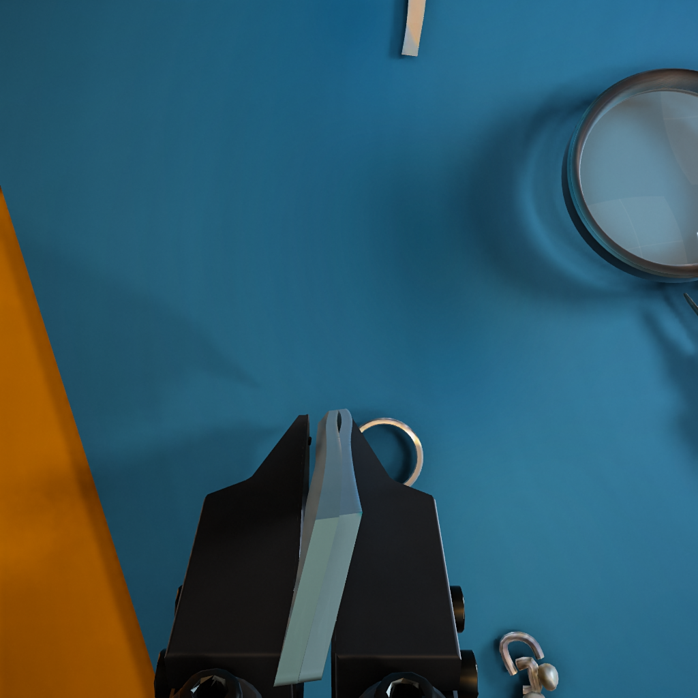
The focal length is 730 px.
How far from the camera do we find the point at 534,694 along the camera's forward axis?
0.525 ft

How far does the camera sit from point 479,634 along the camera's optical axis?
167 millimetres

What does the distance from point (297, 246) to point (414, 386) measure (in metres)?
0.046

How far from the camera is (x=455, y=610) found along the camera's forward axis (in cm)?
8.6

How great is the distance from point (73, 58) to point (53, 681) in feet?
0.514

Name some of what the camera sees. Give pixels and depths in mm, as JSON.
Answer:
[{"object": "paper strip", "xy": [414, 5], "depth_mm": 188}, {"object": "shiny ring", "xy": [417, 448], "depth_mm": 167}, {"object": "grey-green tweezers", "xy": [330, 521], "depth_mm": 36}, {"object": "metallic bead earring", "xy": [548, 681], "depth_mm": 159}]

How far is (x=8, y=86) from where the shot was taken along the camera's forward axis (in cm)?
19.1

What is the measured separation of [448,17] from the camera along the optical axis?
18.9 cm

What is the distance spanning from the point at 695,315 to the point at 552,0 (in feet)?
0.293

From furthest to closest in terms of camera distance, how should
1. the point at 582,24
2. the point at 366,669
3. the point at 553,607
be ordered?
the point at 582,24
the point at 553,607
the point at 366,669

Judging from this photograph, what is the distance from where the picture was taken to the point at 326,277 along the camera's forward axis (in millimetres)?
181

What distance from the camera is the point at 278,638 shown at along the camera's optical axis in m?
0.072

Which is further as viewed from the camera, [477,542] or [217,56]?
[217,56]

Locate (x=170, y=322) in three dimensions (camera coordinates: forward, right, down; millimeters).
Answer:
(181, -45, -7)

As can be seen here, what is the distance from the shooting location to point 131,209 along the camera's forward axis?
0.185m

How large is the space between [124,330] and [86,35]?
0.265 ft

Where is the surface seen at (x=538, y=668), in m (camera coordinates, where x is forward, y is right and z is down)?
(0.162, 0.042, 0.071)

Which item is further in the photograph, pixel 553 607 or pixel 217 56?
pixel 217 56
